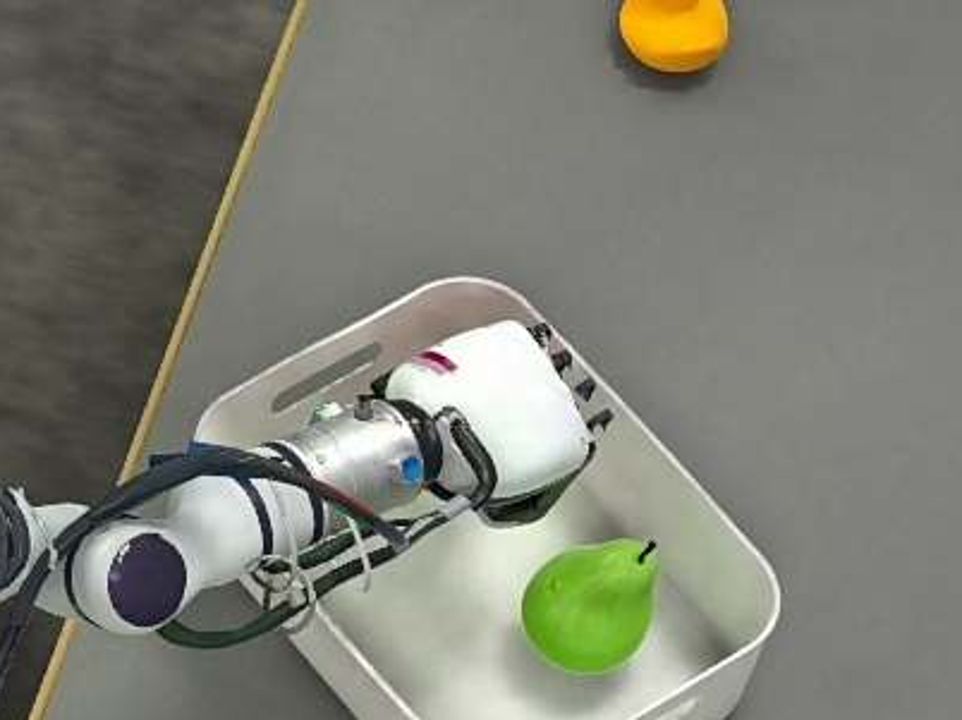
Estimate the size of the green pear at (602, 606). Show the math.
True size ~ 7.3 cm
Edges: (521, 606), (653, 606)
Apparent size = 653 - 521 = 132 px
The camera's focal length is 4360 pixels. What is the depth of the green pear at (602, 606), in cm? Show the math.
Distance = focal length * true size / apparent size = 4360 * 7.3 / 132 = 241.1 cm
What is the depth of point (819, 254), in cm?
255.4
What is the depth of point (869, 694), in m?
2.394
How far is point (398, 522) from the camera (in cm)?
221.9
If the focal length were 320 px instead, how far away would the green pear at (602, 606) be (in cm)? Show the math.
Distance = focal length * true size / apparent size = 320 * 7.3 / 132 = 17.7 cm
